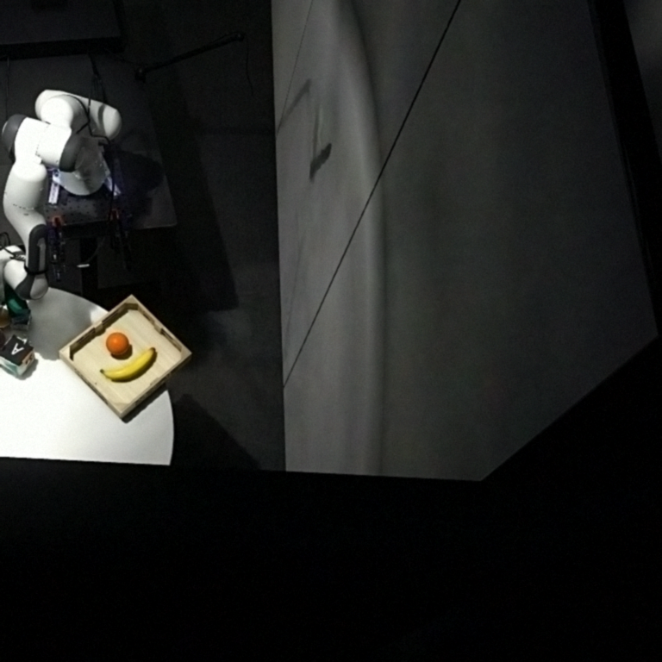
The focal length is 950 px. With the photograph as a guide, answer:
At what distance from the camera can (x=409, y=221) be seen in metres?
2.21

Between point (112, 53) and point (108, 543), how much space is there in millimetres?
2551

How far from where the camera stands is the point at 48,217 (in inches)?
122.24

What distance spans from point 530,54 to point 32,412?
1.95 m

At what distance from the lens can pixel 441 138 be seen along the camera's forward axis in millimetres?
2007

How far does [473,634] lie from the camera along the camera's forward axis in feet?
5.64

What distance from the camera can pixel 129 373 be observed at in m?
2.97

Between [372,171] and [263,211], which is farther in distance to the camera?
[263,211]

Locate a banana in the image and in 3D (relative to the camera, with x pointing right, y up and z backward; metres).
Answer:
[135, 367], at (-0.614, -0.115, -2.976)

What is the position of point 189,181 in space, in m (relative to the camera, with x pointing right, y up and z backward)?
(-0.633, 0.667, -4.221)

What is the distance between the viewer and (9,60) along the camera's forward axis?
332.1cm

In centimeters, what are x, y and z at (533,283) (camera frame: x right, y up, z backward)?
(32.6, 7.7, -151.7)

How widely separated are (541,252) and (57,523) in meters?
0.83

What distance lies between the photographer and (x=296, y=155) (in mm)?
3799

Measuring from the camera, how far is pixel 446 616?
186.7 cm

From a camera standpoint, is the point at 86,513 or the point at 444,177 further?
the point at 444,177

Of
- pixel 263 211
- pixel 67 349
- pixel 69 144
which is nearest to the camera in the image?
pixel 69 144

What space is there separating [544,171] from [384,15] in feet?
3.95
